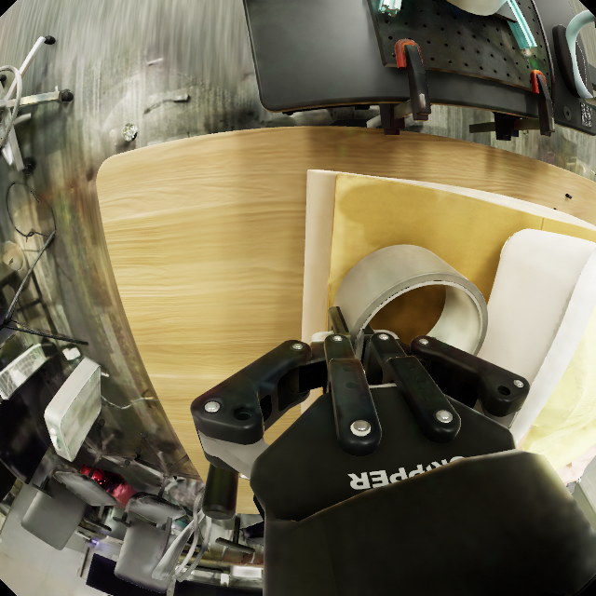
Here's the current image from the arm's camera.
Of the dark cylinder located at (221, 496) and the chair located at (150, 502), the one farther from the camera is the chair.
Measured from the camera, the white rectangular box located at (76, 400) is 112.1 cm away.
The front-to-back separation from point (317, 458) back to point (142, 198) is 32.0 cm.
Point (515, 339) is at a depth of 14.1 cm.
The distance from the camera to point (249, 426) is 7.5 cm.
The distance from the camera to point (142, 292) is 45.7 cm.
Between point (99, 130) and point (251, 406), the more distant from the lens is point (99, 130).
